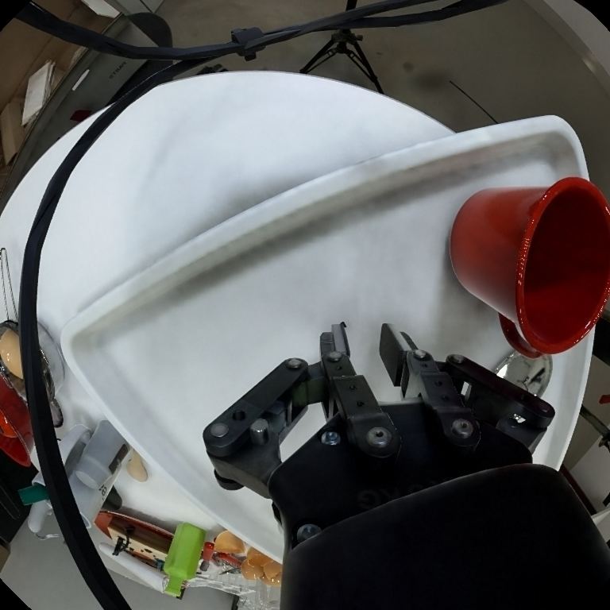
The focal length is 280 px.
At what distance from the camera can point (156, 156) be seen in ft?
0.508

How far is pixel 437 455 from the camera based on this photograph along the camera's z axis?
0.069 meters

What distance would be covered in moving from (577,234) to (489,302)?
8.0 cm

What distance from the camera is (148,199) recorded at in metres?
0.165

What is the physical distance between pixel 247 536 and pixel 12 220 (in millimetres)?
444

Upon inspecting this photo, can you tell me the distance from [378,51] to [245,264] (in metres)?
1.003

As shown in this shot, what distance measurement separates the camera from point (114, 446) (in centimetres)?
21.8

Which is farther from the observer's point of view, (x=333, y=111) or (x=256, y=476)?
(x=333, y=111)

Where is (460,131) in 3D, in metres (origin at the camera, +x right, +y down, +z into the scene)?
(0.541, -0.605, 0.749)

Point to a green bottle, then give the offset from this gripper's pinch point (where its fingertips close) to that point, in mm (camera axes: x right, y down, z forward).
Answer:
[185, 545], offset (-204, 320, 102)

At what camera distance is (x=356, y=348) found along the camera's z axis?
197mm

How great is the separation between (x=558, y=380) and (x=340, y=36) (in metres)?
0.827

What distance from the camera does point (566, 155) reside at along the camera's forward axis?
12.6 cm

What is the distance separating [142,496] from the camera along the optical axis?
0.289m

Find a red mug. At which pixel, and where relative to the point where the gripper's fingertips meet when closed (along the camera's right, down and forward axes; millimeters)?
(534, 285), offset (130, -34, -15)

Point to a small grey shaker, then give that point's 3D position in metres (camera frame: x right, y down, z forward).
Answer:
(98, 450), at (-0.203, 0.144, 0.200)

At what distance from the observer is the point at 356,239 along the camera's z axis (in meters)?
0.171

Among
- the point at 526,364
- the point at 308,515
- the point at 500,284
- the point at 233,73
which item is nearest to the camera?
the point at 308,515

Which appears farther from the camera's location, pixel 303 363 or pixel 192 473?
pixel 192 473

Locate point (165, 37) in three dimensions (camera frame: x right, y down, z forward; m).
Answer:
(-0.258, -0.494, 0.307)
